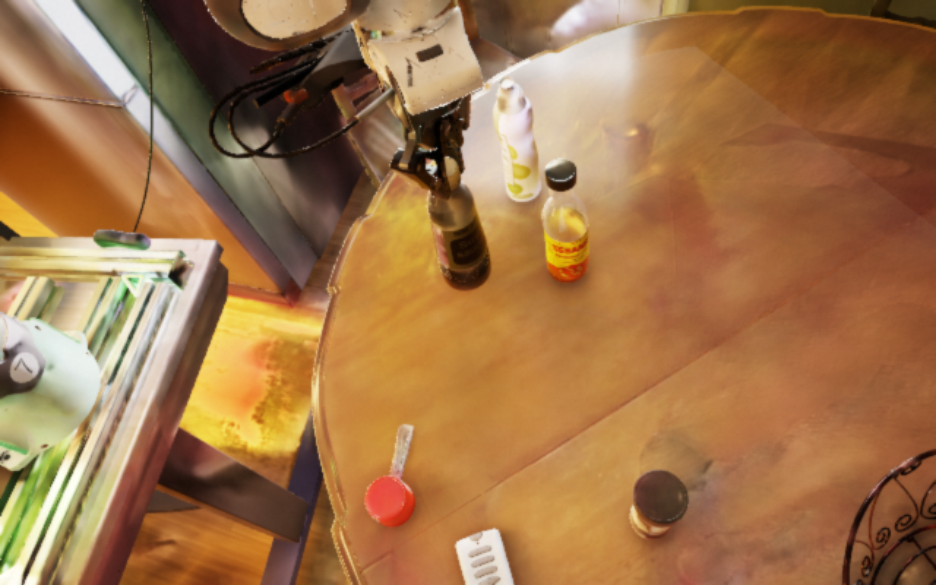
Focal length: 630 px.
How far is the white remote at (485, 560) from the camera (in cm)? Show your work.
Physical size: about 5.0 cm
Edge pixels: (460, 568), (505, 555)
Apparent size = sqrt((505 - 460)^2 + (568 - 555)^2) = 47 px
Distance from the camera = focal length * physical size / apparent size = 630 * 5.0 / 47 = 67.0 cm
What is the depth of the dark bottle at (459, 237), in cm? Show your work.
Physical size: about 6.1 cm
Edge pixels: (434, 244), (483, 231)
Apparent size = sqrt((483 - 434)^2 + (244 - 231)^2) = 51 px
Distance from the camera = focal length * physical size / apparent size = 630 * 6.1 / 51 = 75.4 cm
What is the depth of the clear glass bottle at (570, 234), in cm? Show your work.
Physical size: about 5.5 cm
Edge pixels: (544, 236), (589, 233)
Apparent size = sqrt((589 - 544)^2 + (236 - 233)^2) = 45 px
Distance from the camera = focal length * physical size / apparent size = 630 * 5.5 / 45 = 77.0 cm
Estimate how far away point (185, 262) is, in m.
0.939
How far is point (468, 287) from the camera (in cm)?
82.1
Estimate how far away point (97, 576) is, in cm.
78.4
